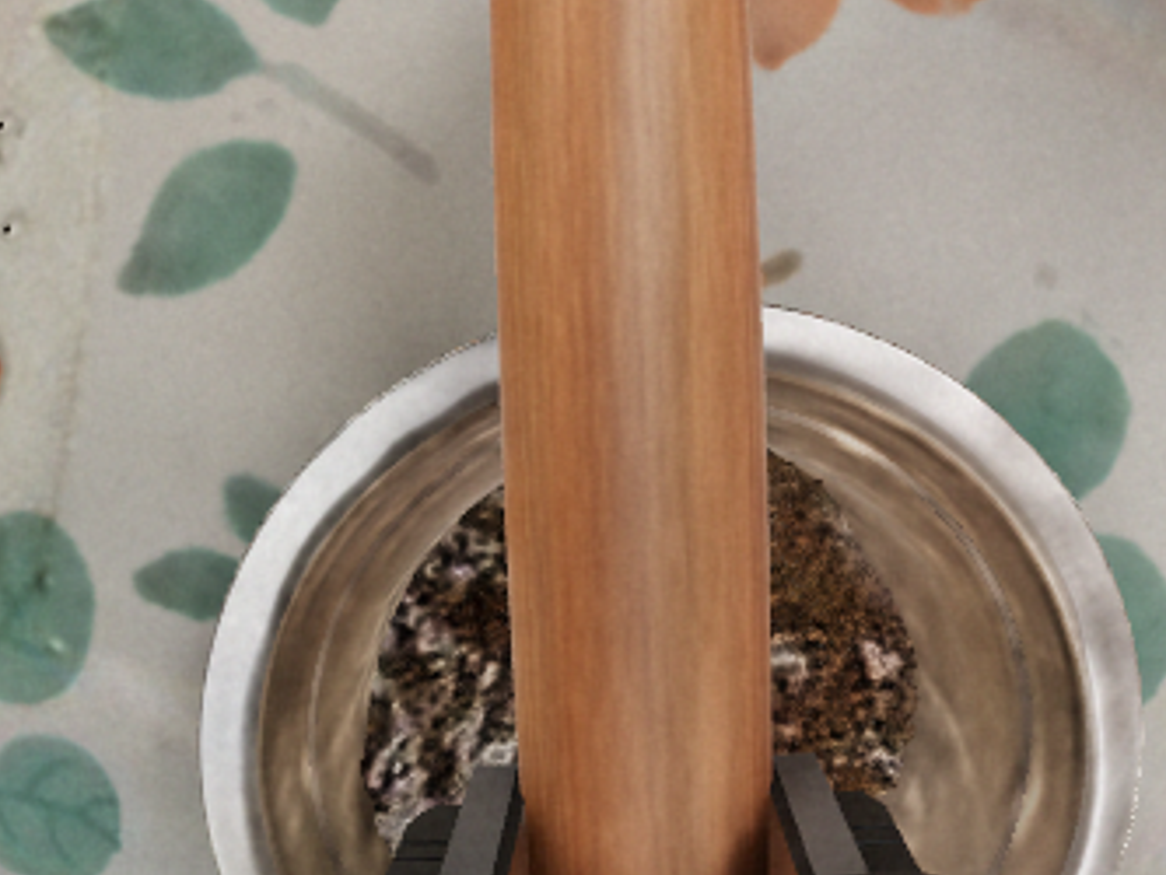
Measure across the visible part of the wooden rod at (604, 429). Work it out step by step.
Physical span ~ 2.6 cm
Edge pixels: (501, 433), (766, 424)
Span in the image = sqrt((766 - 501)**2 + (433 - 424)**2) = 265 px
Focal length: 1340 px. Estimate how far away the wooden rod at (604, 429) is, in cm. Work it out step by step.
Depth = focal length * physical span / span in the image = 1340 * 2.6 / 265 = 13.1 cm
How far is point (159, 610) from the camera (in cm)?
22.1
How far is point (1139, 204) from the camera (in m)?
0.210
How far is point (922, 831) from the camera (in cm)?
21.6
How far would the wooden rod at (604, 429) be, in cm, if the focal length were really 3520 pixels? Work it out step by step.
Depth = focal length * physical span / span in the image = 3520 * 2.6 / 265 = 34.5 cm
